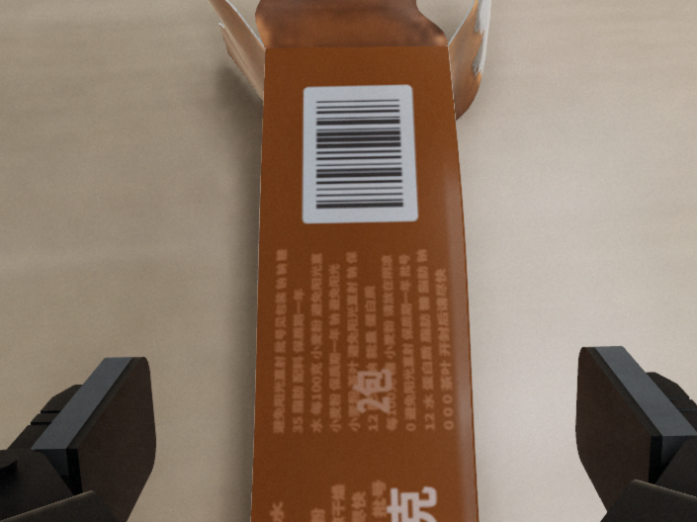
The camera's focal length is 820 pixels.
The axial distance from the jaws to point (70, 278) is 10 centimetres.
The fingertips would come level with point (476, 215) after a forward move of 11 centimetres.
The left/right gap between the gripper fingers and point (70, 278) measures 9 centimetres to the left.
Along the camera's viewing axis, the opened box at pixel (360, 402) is 18 centimetres out.
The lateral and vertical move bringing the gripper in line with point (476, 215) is 4 centimetres to the right and 1 centimetre up.
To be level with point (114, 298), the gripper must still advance 9 centimetres.
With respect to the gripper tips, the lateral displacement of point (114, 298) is 8 centimetres to the left.
